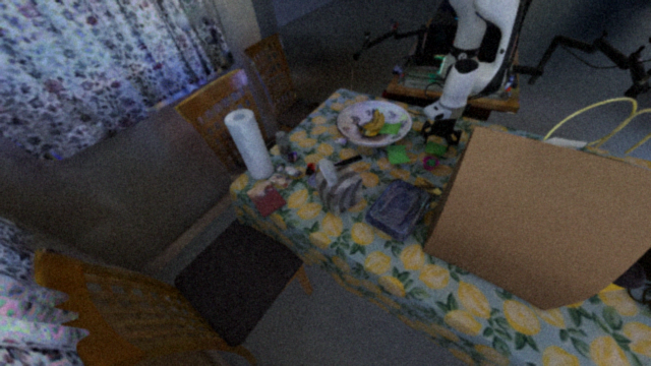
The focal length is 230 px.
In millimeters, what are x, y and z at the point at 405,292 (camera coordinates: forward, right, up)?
(651, 226, -310)

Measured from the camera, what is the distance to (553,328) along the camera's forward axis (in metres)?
0.560

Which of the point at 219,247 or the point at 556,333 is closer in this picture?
the point at 556,333

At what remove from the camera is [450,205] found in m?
0.555

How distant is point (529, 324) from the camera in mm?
570

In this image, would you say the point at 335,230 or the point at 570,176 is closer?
the point at 570,176

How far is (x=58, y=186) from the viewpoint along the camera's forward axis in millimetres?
995

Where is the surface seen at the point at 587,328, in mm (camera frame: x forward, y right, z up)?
(554, 632, -352)

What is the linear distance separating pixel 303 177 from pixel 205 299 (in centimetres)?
62.7

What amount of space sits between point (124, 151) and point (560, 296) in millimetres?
1702

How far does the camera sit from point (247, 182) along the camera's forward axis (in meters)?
0.968

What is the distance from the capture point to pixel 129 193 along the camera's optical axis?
4.054 feet

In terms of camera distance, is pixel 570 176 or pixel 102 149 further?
pixel 102 149

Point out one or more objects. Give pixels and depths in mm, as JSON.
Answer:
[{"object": "paper towel roll", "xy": [259, 167], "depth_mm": 916}, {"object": "chair", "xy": [261, 50], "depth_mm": 1511}, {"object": "brown paper bag", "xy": [556, 227], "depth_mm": 460}]

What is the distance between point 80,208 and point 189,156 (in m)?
0.549

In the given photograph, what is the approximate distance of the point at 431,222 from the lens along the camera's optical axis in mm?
768

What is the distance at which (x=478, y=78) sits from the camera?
2.518ft

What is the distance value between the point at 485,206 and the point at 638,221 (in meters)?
0.218
